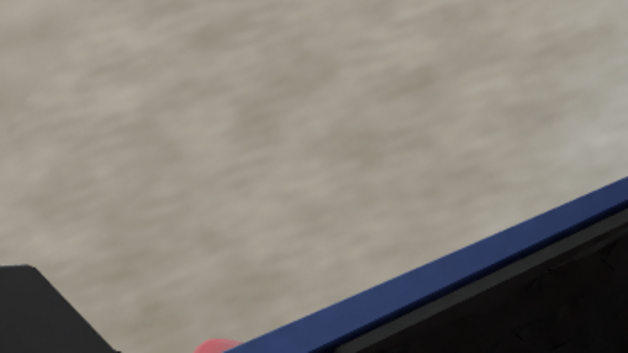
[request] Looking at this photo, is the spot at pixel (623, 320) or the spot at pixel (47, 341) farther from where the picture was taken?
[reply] The spot at pixel (623, 320).
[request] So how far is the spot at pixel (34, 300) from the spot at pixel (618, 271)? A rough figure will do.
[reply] 3 inches.
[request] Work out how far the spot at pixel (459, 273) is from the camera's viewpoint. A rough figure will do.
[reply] 21 inches.
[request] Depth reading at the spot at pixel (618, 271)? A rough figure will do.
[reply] 21 inches.
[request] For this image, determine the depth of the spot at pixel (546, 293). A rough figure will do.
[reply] 21 inches.
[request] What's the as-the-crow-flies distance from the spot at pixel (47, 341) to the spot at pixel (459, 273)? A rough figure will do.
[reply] 3 inches.
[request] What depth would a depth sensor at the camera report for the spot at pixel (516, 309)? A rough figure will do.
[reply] 21 inches.
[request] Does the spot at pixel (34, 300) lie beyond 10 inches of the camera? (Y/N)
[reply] Y.
